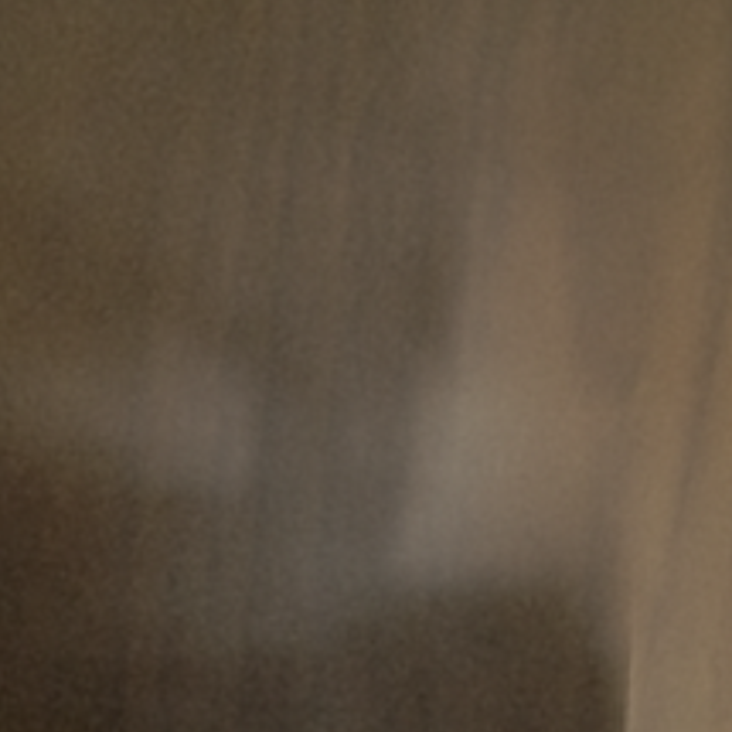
Which is at a greater distance from the camera, the surface at [8, 400] or the surface at [669, 355]? Answer: That's the surface at [669, 355].
Along the viewing direction, how far away is the surface at [400, 311]? Answer: 17.4 cm from the camera.
Range to the surface at [209, 362]? Answer: About 16.7 cm from the camera.
Find the depth of the surface at [464, 243]. Answer: Close to 17.5 cm.
does the surface at [526, 141] exceed 10 cm in distance from the camera
Reply YES or NO. Answer: YES
